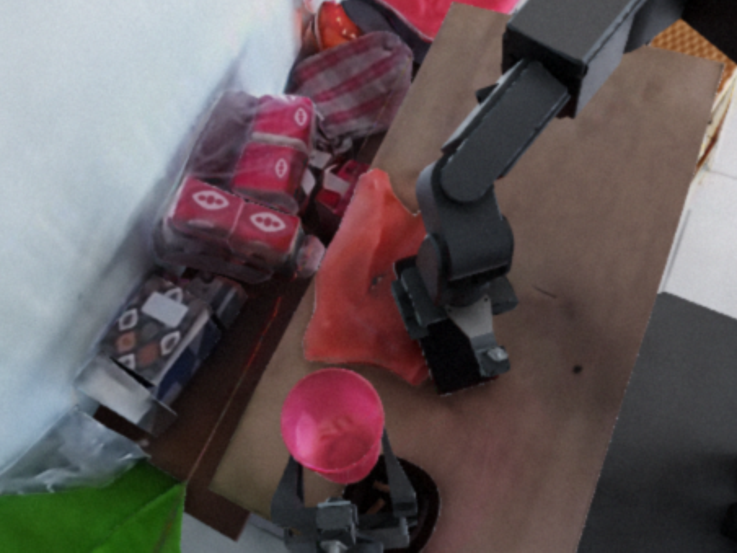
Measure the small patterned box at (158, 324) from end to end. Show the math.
Physical size ≈ 15.2 cm
Edge pixels: (126, 367), (185, 290)
Size in the image = √((185 - 126)² + (367 - 290)²) = 97 px
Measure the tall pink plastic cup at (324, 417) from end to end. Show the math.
Physical size ≈ 9.4 cm
Edge pixels: (285, 398), (381, 446)
Size in the image = √((381 - 285)² + (446 - 398)²) = 107 px
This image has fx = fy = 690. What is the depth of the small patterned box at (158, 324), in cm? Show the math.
Distance from the camera = focal length × physical size / size in the image = 690 × 15.2 / 97 = 108.1 cm
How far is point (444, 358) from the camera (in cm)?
79.5
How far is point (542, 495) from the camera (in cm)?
74.7
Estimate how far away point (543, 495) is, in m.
0.747
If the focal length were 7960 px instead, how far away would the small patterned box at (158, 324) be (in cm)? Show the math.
Distance from the camera = focal length × physical size / size in the image = 7960 × 15.2 / 97 = 1247.3 cm
